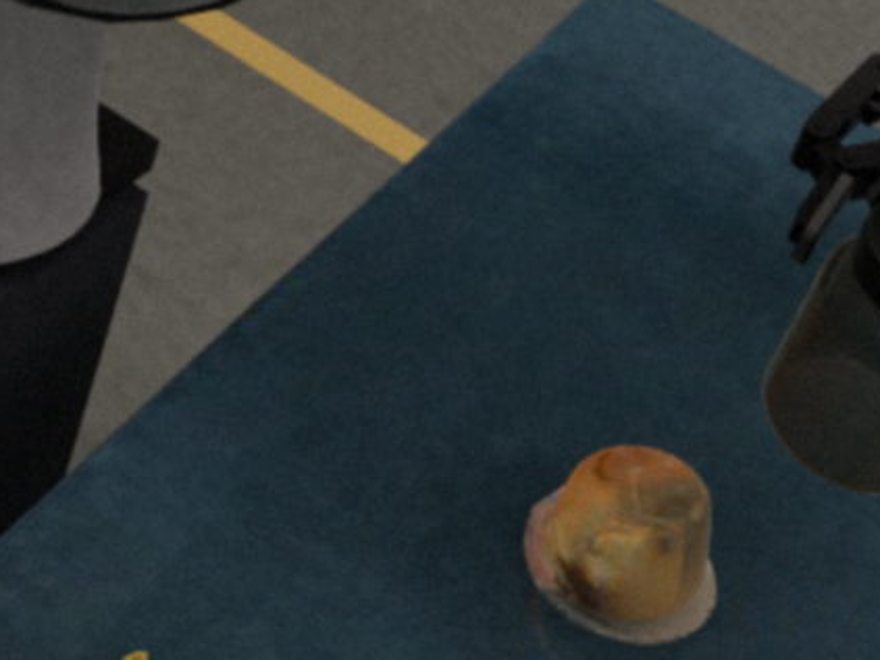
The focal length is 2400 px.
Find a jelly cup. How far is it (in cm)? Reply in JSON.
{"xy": [583, 563], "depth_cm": 106.0}
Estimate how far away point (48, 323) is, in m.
1.153
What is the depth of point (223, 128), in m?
2.407
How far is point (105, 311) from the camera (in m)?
1.211
